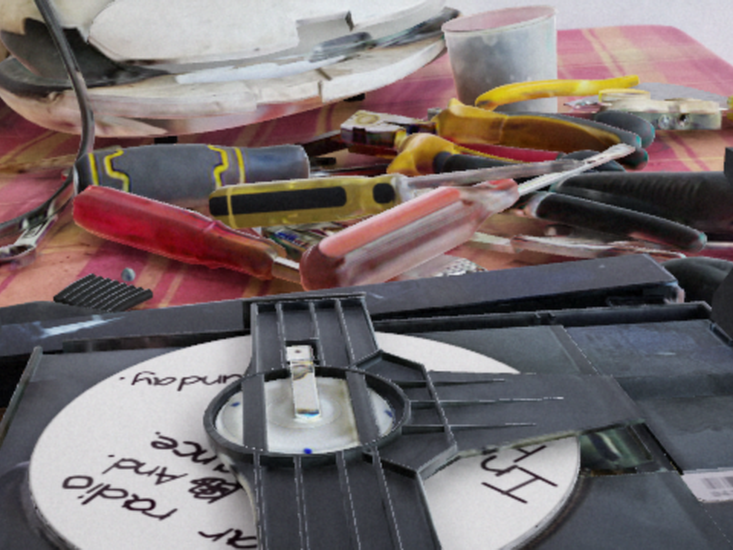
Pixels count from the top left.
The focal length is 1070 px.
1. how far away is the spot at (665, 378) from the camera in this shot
Around 10.5 inches
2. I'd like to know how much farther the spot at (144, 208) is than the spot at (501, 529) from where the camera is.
Around 11.0 inches
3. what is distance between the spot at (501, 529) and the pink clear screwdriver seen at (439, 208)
Around 8.9 inches
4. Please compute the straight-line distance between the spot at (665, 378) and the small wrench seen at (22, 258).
Around 12.2 inches
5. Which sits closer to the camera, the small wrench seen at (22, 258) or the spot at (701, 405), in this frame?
The spot at (701, 405)
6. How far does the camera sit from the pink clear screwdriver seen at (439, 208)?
Around 16.3 inches
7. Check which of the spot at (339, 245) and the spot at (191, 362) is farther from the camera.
The spot at (339, 245)
